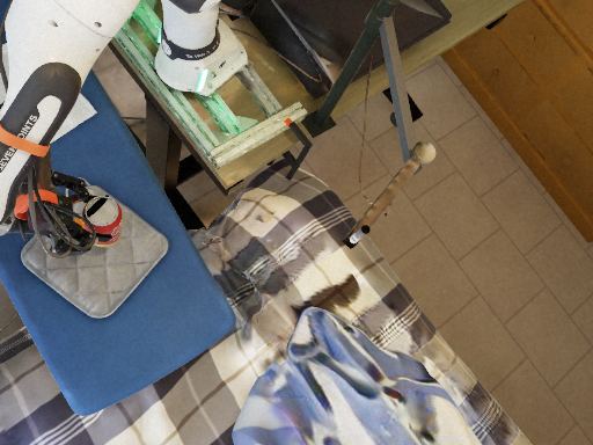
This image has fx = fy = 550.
1. Taking 3.9m as the threshold, is the spot at (372, 116) beyond it from the camera?
nope
2. closer one? the spot at (459, 323) / the spot at (78, 102)
the spot at (78, 102)
3. Say whether the spot at (203, 296) is located less than 1.7m from the camera that shot this.
yep
